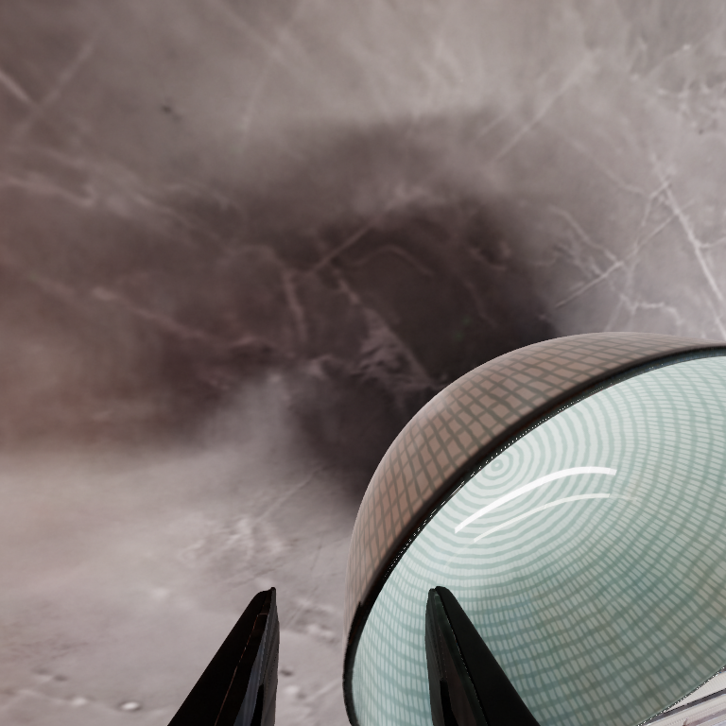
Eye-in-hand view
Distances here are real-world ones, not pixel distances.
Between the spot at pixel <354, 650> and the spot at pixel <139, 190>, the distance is 96 millimetres.
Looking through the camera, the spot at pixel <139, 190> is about 90 millimetres away.
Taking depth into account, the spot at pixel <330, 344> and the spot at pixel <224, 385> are 29 millimetres apart.
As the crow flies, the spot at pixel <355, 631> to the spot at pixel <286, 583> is 87 millimetres.
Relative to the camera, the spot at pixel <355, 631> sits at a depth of 68 millimetres.
